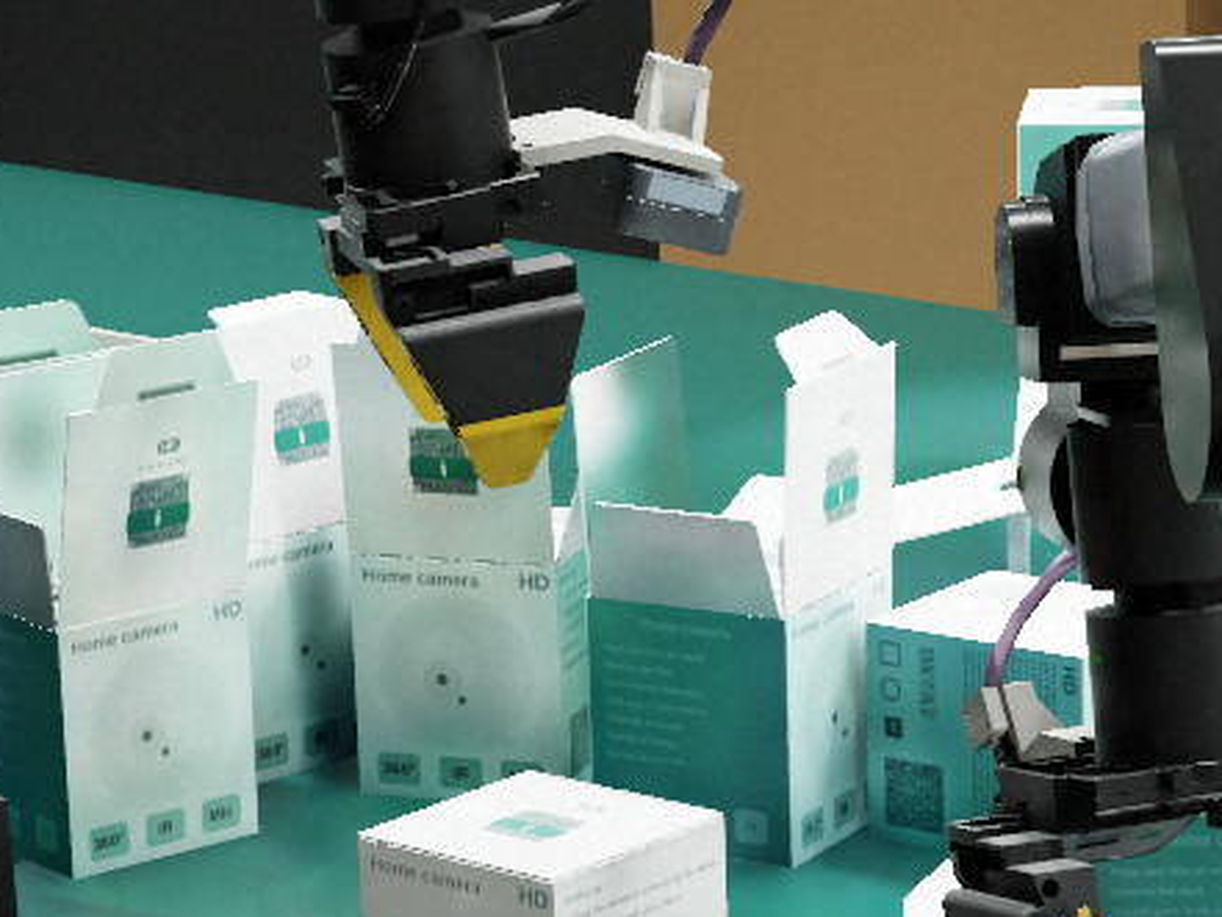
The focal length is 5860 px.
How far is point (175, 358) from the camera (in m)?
2.19
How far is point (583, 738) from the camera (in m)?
2.32
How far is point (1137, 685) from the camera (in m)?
1.75
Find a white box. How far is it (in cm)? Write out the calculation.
Location: (120, 444)
Opposite edges: (98, 355), (98, 872)
Apparent span = 872 - 355 = 517 px
True span ≈ 20.5 cm
Distance from the camera = focal length × true span / apparent span = 5860 × 20.5 / 517 = 232.4 cm
